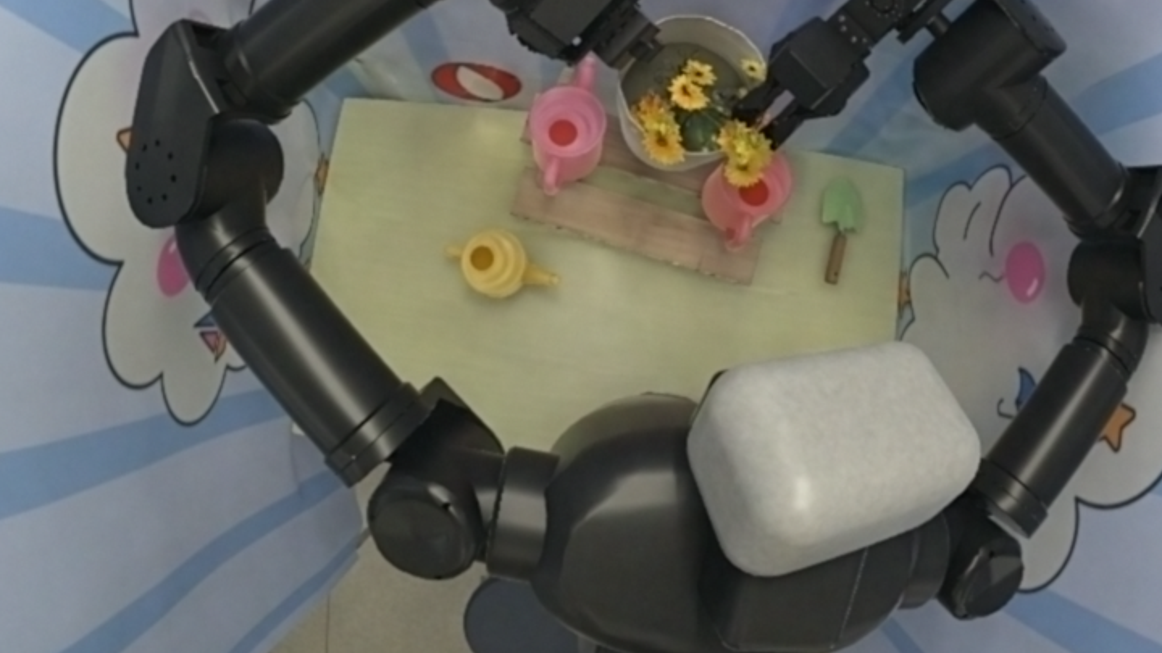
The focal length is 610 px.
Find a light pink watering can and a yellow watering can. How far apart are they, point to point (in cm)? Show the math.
Light pink watering can: pixel (560, 152), depth ≈ 74.4 cm
Yellow watering can: pixel (510, 266), depth ≈ 86.7 cm
Difference across the image ≈ 16.4 cm
Depth difference = 86.7 − 74.4 = 12.3 cm
Distance = √(difference across the image² + depth difference²) = √(16.4² + 12.3²) = 20.5 cm
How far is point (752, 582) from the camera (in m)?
0.29
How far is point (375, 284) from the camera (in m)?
0.96
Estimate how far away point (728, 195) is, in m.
0.75
